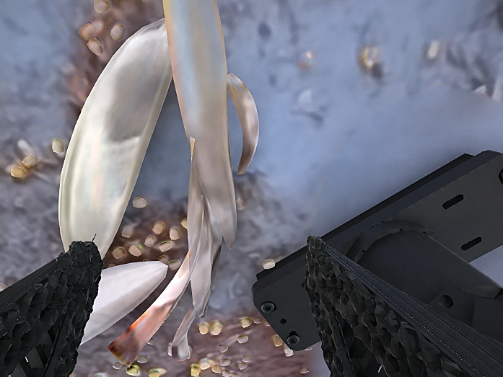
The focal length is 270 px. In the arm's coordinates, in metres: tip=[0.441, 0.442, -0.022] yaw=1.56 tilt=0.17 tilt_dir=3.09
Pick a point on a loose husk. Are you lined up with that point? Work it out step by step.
Loose husk: at (200, 103)
Where the gripper would land: (203, 181)
Error right in the image ≈ -0.002 m
Error up in the image ≈ 0.049 m
Image right, in the arm's axes = (cos(yaw), sin(yaw)) = (cos(1.56), sin(1.56)) = (0.011, 1.000)
Image up, in the arm's axes = (-sin(yaw), cos(yaw)) = (-1.000, 0.011)
Move = error right × image right + error up × image up = -0.002 × (0.011, 1.000) + 0.049 × (-1.000, 0.011) = (-0.049, -0.001) m
Target = tip + move = (0.441, 0.442) + (-0.049, -0.001) = (0.392, 0.441) m
Distance to move = √((-0.049)² + (-0.001)²) = 0.049 m
Lined up (within 0.02 m)? 0.049 ≥ 0.02, so no
